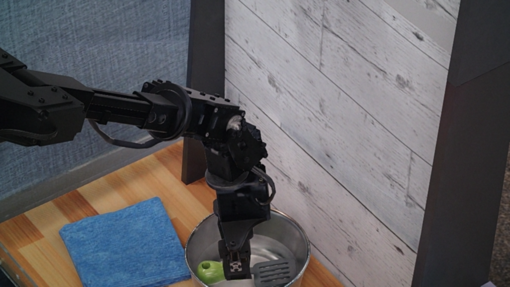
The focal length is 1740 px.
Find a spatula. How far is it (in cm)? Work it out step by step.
Pixel: (292, 264)
Edges: (253, 276), (296, 269)
Size in pixels = sqrt((296 - 253)**2 + (276 - 269)**2) = 44 px
Actual size ~ 4.1 cm
Distance from the camera = focal length * actual size / size in pixels = 1740 * 4.1 / 44 = 162.1 cm
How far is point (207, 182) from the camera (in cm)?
153.7
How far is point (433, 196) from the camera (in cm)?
138.1
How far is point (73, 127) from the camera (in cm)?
127.3
